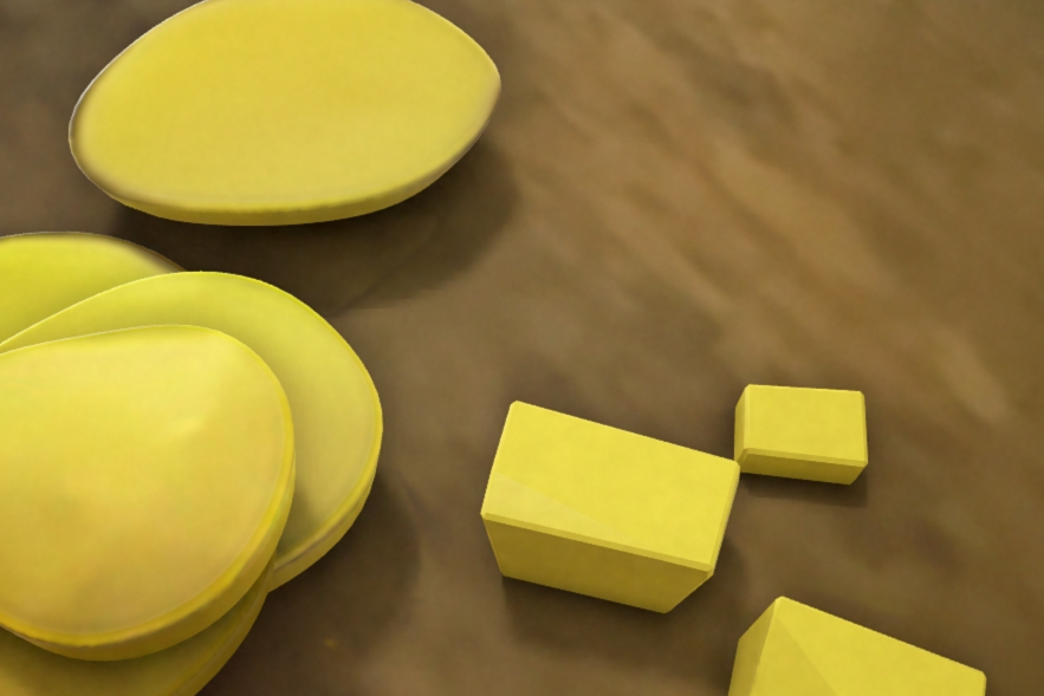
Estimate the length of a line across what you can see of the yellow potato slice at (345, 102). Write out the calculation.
Actual size ≈ 5.9 cm
Edges: (78, 102), (498, 102)
Apparent size = 498 - 78 = 420 px
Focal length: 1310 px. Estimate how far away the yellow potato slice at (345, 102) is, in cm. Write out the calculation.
Distance = focal length * actual size / apparent size = 1310 * 5.9 / 420 = 18.4 cm
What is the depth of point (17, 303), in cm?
17.4
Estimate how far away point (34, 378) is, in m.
0.135
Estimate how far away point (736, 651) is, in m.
0.169
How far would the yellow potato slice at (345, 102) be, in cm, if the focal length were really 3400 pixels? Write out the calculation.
Distance = focal length * actual size / apparent size = 3400 * 5.9 / 420 = 47.8 cm
